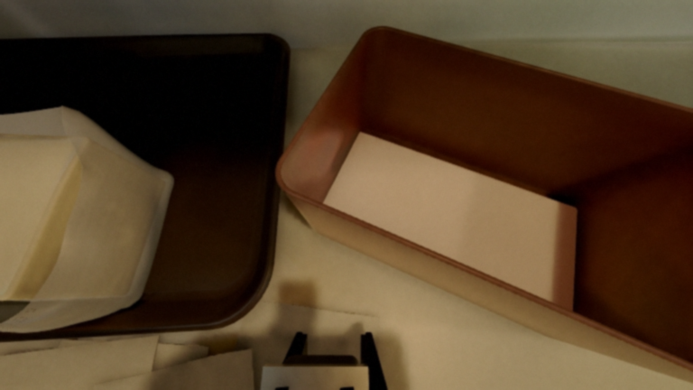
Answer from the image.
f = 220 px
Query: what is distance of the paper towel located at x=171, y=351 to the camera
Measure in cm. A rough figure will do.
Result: 15 centimeters.
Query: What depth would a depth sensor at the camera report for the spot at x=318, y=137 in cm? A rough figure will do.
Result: 13 centimeters.
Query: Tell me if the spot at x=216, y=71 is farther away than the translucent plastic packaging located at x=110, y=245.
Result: Yes.
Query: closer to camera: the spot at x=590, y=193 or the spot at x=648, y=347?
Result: The spot at x=648, y=347.
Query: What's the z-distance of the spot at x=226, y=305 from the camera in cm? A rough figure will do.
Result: 16 centimeters.
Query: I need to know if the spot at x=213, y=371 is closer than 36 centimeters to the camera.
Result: Yes.
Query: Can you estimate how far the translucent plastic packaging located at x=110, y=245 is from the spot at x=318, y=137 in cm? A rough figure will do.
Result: 14 centimeters.
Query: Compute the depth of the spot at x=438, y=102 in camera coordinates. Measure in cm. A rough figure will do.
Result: 17 centimeters.
